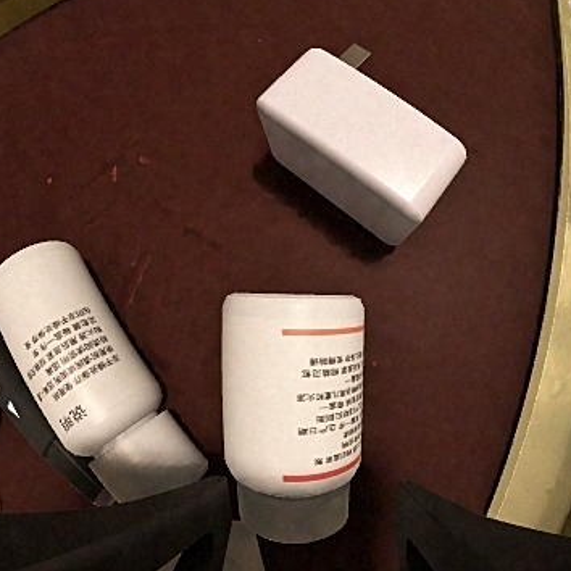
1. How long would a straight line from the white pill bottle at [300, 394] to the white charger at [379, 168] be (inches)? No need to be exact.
2 inches.
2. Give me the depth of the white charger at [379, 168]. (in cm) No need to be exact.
7 centimeters.
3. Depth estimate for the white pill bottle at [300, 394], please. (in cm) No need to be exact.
8 centimeters.
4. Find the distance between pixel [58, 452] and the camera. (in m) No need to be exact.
0.10 meters.
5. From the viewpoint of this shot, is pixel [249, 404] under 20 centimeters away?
Yes.
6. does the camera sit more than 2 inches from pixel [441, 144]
Yes.
